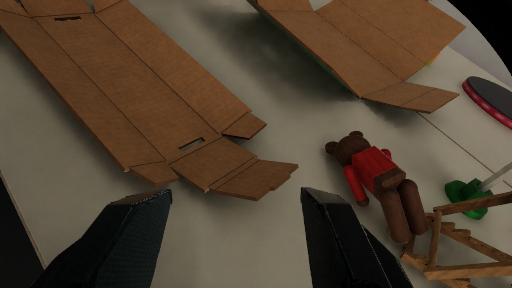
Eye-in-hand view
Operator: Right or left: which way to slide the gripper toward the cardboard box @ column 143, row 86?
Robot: left
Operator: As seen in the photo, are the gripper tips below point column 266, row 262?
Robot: no
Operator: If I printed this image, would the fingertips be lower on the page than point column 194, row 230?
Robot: no
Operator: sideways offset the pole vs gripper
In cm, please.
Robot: right 22.1 centimetres
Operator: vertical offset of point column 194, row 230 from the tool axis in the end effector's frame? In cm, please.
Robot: down 5.4 centimetres
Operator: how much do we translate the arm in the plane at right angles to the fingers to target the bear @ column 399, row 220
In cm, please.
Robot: right 10.4 centimetres, down 6.8 centimetres
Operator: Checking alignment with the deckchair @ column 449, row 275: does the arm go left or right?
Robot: right
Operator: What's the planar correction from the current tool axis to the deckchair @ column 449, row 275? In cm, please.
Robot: right 12.7 centimetres, down 8.9 centimetres
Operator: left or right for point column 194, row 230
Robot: left
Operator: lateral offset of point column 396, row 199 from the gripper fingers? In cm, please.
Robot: right 10.1 centimetres
